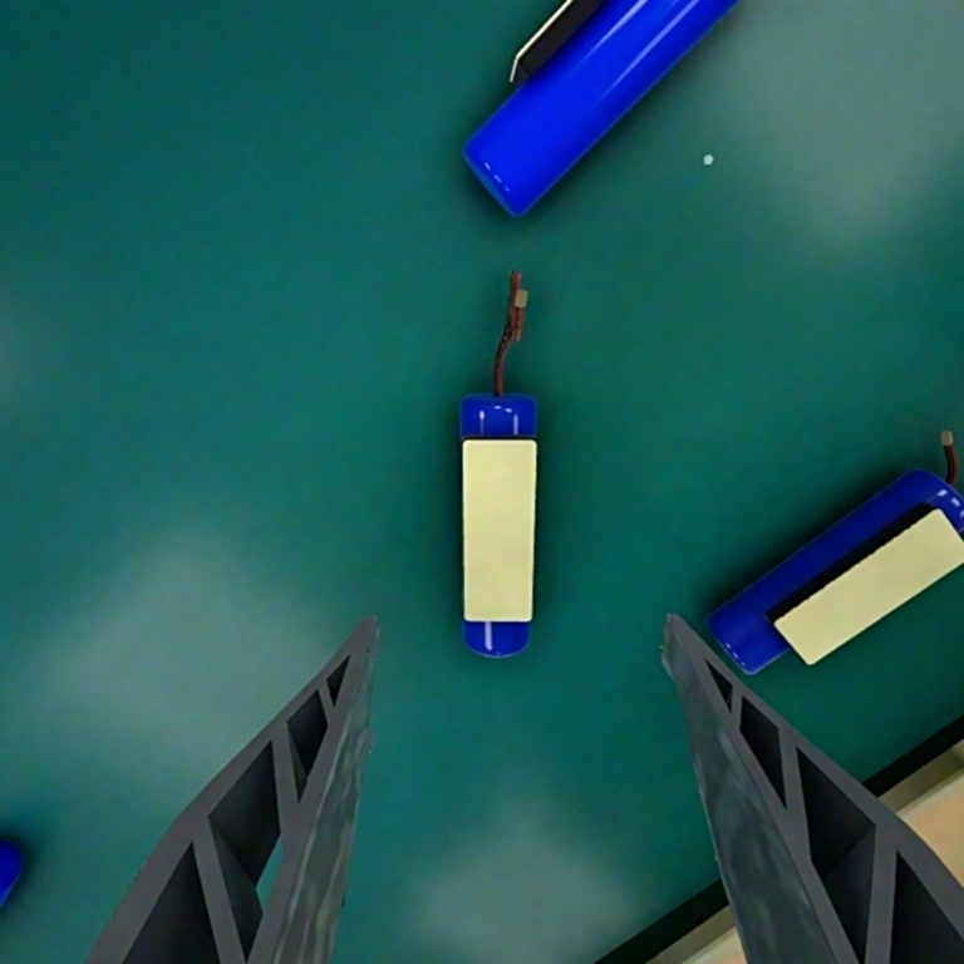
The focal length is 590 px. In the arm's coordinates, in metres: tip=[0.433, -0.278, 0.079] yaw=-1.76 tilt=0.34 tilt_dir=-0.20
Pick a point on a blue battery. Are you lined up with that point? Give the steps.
Blue battery: at (546, 141)
Spot straight below the gripper: (512, 567)
Error right in the picture ≈ 0.006 m
Error up in the picture ≈ 0.087 m
Picture right, in the arm's axes = (cos(yaw), sin(yaw)) = (cos(-1.76), sin(-1.76)) = (-0.188, -0.982)
Picture up, in the arm's axes = (-sin(yaw), cos(yaw)) = (0.982, -0.188)
Move = error right · picture right + error up · picture up = 0.006 · (-0.188, -0.982) + 0.087 · (0.982, -0.188) = (0.084, -0.022) m
Goal = tip + move = (0.433, -0.278) + (0.084, -0.022) = (0.517, -0.300) m
Length of the move = √(0.084² + (-0.022)²) = 0.087 m
Lined up (within 0.02 m)? 0.087 ≥ 0.02, so no
